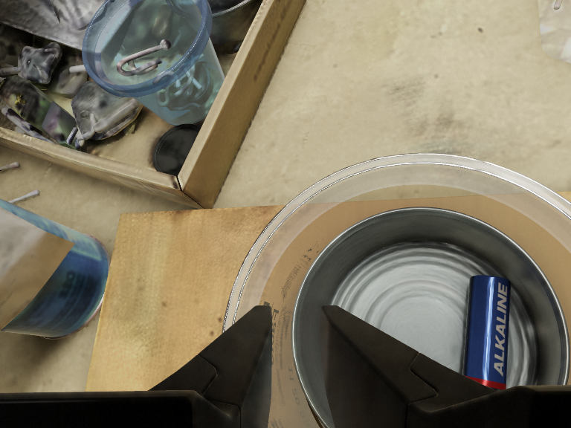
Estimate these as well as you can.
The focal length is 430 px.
Q: Depth reading at the battery at x=487, y=352 (inches)?
A: 5.7
Q: Is the spot at x=479, y=344 nearer to the point the photo was taken from than the spot at x=508, y=106? Return a boolean.
A: true
Q: Which of the spot at x=389, y=397 and the spot at x=119, y=228 is at the front, depth-wise?
A: spot at x=389, y=397
